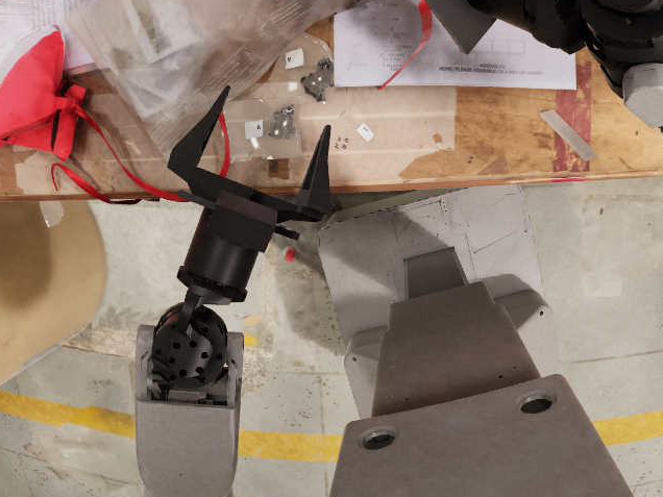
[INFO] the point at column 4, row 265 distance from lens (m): 1.12
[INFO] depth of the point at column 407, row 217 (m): 1.18
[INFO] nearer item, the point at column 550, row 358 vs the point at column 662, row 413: point at column 550, row 358
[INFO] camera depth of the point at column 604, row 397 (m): 1.48
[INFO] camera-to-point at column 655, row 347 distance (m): 1.42
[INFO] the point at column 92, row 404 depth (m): 1.73
